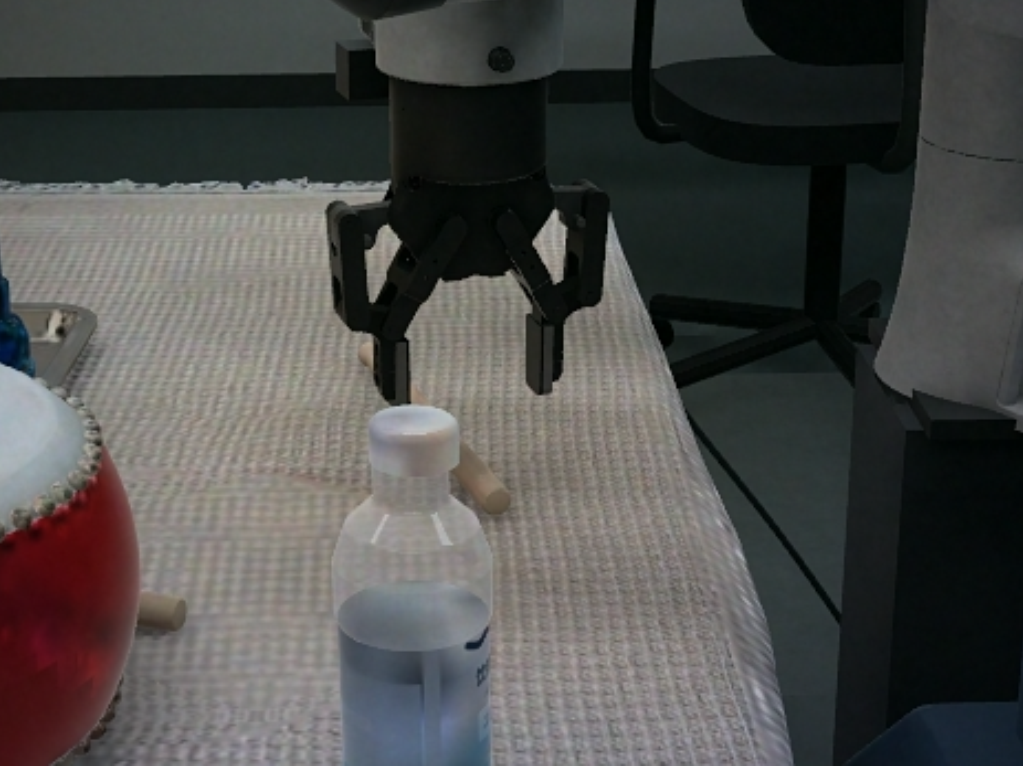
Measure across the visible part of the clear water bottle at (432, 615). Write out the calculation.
True size ≈ 5.3 cm
Endpoints: (335, 615), (489, 615)
Size in pixels = 489 − 335 = 154 px
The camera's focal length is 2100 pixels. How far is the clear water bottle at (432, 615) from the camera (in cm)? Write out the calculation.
Depth = focal length × true size ÷ size in pixels = 2100 × 5.3 ÷ 154 = 72.3 cm
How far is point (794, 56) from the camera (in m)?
2.77
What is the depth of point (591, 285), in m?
1.04
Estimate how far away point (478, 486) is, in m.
1.04
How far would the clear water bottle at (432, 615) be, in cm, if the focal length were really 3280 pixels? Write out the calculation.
Depth = focal length × true size ÷ size in pixels = 3280 × 5.3 ÷ 154 = 112.9 cm
